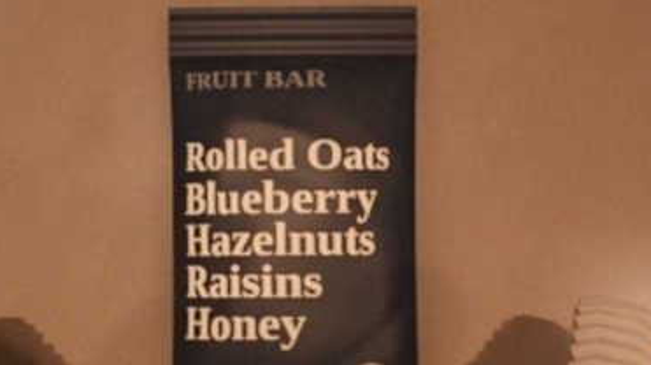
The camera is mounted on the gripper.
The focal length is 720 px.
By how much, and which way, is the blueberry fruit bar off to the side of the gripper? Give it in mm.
right 9 mm
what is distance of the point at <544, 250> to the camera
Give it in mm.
183 mm
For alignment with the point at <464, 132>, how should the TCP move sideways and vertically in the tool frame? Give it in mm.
right 51 mm and up 26 mm
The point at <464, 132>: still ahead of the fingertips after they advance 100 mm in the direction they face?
no
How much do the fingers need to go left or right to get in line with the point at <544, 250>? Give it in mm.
right 71 mm
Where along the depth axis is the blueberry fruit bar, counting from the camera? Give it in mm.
167 mm
